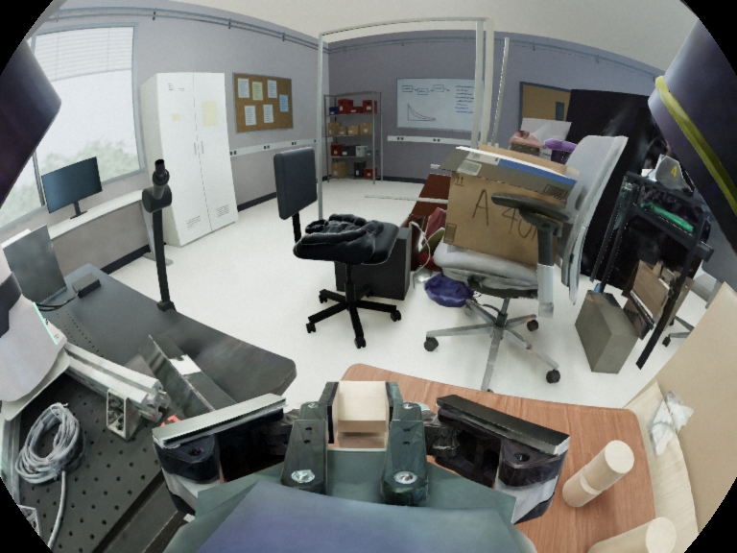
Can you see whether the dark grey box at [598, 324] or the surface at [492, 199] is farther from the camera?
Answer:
The dark grey box at [598, 324] is more distant.
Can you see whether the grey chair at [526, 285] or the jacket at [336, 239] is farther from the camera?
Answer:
The jacket is more distant.
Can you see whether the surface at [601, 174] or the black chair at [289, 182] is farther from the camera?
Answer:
The black chair at [289, 182] is more distant.
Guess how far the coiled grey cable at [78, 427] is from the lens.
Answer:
Around 18.4 centimeters.
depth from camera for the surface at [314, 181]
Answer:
147.8 centimeters, roughly.
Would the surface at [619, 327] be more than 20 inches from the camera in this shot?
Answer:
Yes
